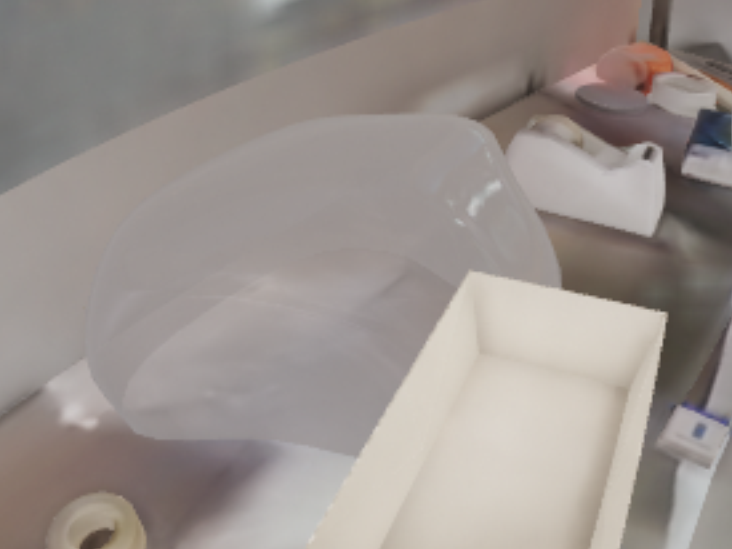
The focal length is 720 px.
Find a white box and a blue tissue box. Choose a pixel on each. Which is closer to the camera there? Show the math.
White box: at (512, 390), depth ≈ 29.1 cm
Blue tissue box: at (714, 145), depth ≈ 64.0 cm
Comparison: 29.1 < 64.0
Closer to the camera: white box
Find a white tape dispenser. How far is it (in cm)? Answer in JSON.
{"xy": [634, 182], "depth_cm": 55.5}
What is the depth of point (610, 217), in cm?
58.1
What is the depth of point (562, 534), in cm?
23.7
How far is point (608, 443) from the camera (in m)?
0.269
